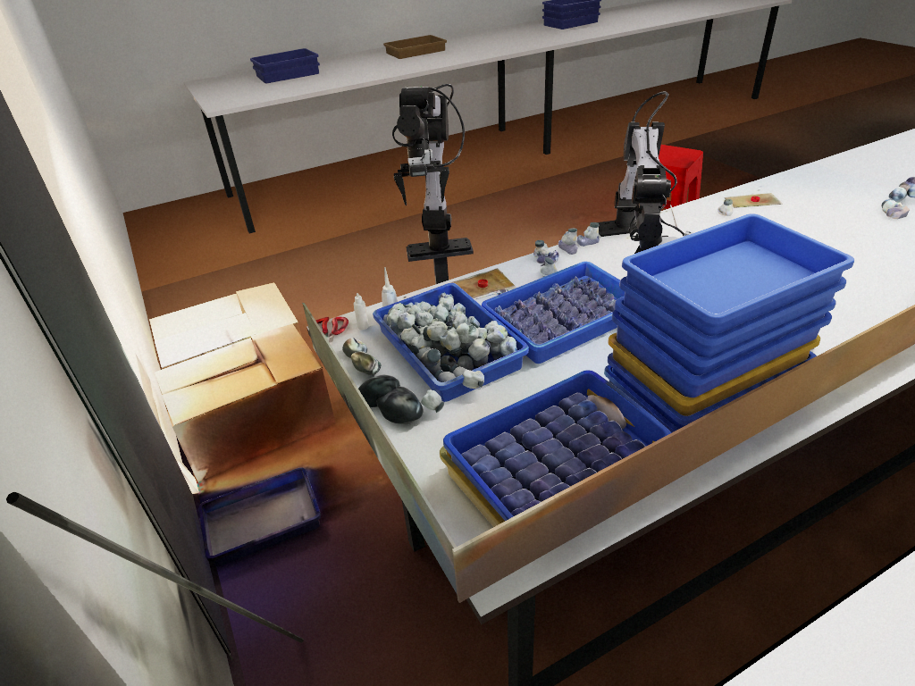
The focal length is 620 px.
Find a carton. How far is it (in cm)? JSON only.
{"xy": [172, 346], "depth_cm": 250.1}
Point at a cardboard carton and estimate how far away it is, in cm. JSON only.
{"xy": [204, 402], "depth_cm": 221.8}
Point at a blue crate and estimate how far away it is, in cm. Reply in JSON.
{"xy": [239, 520], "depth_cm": 215.3}
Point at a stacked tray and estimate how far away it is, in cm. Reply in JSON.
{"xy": [750, 329], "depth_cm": 112.6}
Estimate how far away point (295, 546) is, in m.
2.062
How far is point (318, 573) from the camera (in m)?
1.975
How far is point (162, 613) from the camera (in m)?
1.206
